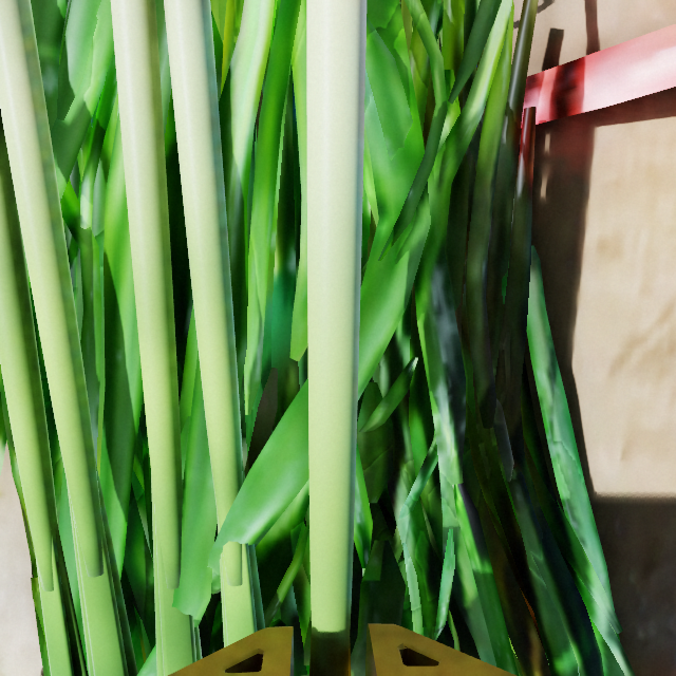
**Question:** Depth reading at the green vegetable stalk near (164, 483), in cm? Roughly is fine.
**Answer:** Roughly 11 cm.

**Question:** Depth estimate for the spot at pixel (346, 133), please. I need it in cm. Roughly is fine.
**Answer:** Roughly 7 cm.

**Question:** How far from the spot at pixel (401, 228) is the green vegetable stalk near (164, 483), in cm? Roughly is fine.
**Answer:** Roughly 6 cm.

